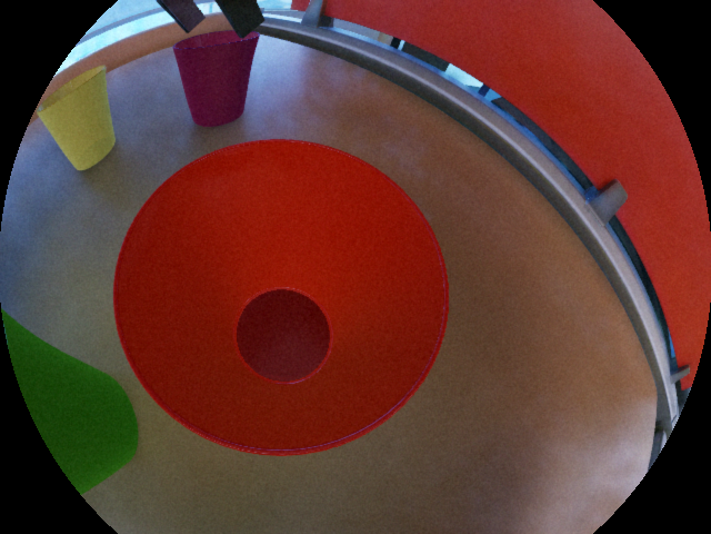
Depth of point (568, 336) from the viewer? (in inches)
7.0 in
Depth of point (466, 299) from the viewer? (in inches)
6.3 in
Depth of the purple plastic cup near (221, 81) from the viewer? (in inches)
5.4 in
